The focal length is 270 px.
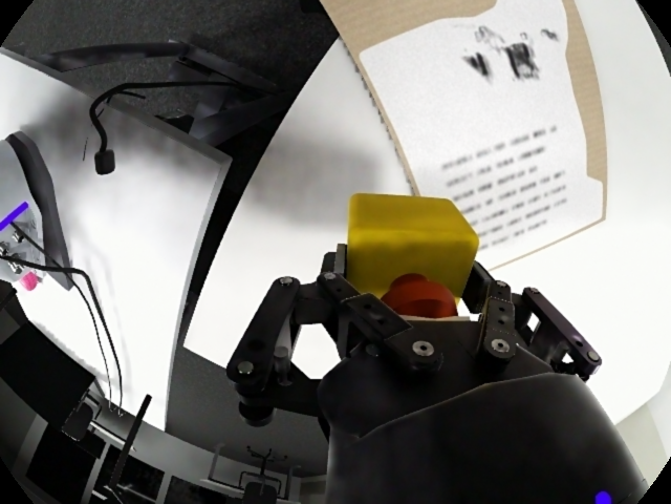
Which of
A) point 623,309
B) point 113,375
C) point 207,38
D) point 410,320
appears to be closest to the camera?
point 410,320

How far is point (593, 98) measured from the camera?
0.444 ft

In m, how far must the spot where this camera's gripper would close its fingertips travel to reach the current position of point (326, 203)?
0.09

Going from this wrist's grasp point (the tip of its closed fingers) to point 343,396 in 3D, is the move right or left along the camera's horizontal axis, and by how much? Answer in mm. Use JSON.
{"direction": "left", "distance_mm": 40}

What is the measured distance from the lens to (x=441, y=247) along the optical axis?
4.96 inches

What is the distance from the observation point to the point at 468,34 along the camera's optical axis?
134mm

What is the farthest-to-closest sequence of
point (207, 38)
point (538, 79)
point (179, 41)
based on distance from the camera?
point (207, 38) → point (179, 41) → point (538, 79)

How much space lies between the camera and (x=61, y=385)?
0.43 meters

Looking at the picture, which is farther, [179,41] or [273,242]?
[179,41]

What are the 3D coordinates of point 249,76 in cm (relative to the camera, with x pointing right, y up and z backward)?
(-26.6, 53.9, -68.1)

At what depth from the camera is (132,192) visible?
206mm

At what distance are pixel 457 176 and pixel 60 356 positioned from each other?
1.09 meters

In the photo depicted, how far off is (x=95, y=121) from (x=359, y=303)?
25.5 centimetres

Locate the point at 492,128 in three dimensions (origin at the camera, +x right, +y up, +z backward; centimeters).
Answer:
(12.3, 9.7, -17.3)

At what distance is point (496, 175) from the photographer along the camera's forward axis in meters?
0.19

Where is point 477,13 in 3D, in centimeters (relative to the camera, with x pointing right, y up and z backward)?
(10.4, 17.4, -12.3)

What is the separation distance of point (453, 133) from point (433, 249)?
4.40 inches

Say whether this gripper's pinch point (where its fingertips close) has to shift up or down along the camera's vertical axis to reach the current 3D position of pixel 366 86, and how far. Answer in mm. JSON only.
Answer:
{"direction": "up", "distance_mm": 124}

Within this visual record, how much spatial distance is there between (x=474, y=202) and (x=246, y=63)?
89.7 centimetres

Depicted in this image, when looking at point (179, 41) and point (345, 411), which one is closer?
point (345, 411)

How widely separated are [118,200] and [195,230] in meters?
0.10

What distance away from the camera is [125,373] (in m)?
0.46

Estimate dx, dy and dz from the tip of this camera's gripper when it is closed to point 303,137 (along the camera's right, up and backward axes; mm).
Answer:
(-67, 93, -25)

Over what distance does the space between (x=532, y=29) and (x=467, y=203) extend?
0.17m

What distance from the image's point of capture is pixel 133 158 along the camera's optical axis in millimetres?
186

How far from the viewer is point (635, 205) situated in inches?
7.18
